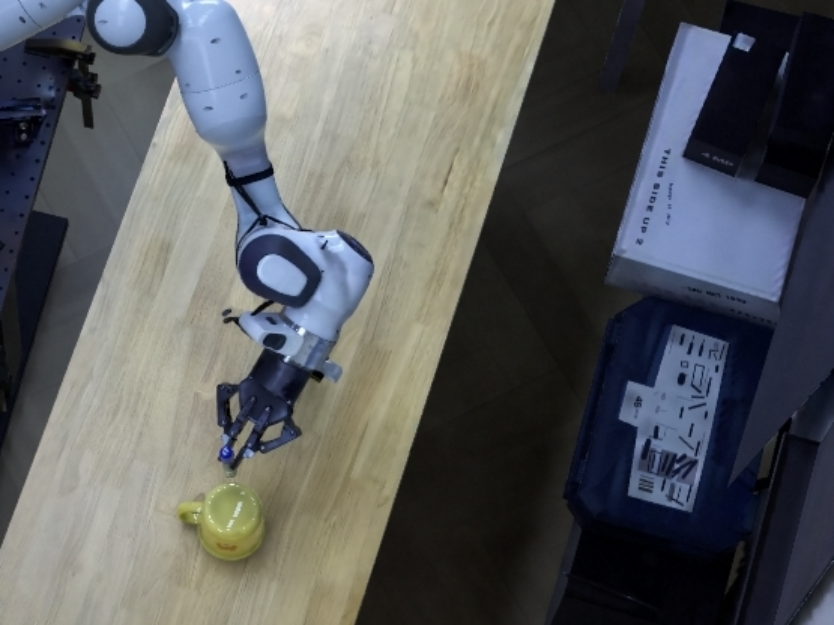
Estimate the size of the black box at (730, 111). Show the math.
Physical span ≈ 21.4 cm
Opposite edges: (708, 166), (760, 40)
Span in the image = √((760 − 708)² + (166 − 40)²) = 136 px
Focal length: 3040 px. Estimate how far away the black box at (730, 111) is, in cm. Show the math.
Distance = focal length × physical span / span in the image = 3040 × 21.4 / 136 = 478.4 cm
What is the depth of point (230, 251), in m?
4.514
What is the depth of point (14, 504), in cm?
507.6
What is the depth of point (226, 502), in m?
4.279
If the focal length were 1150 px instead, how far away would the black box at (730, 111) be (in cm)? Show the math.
Distance = focal length × physical span / span in the image = 1150 × 21.4 / 136 = 181.0 cm
